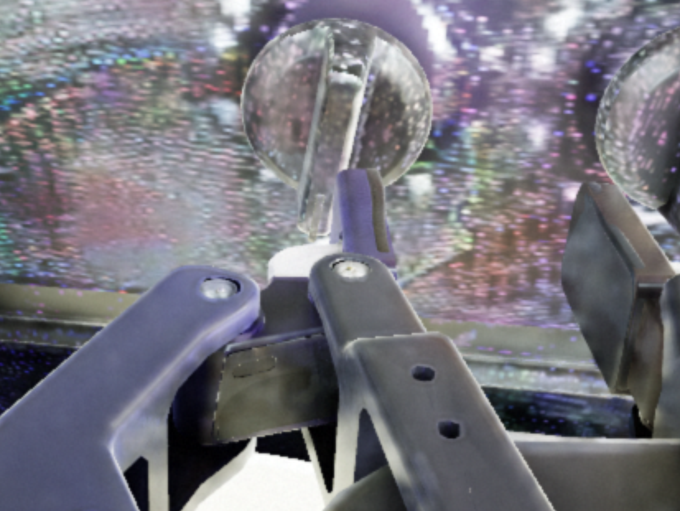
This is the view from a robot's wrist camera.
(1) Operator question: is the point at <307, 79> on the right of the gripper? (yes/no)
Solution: no
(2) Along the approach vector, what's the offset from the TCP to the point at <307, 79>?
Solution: About 3 centimeters along the axis.
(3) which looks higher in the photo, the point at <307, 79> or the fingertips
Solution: The point at <307, 79> is higher in the photo.
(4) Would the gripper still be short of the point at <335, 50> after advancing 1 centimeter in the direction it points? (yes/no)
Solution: yes
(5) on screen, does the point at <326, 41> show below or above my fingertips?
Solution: In the image, the point at <326, 41> is above the fingertips.
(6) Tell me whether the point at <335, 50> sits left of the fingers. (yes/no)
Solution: yes
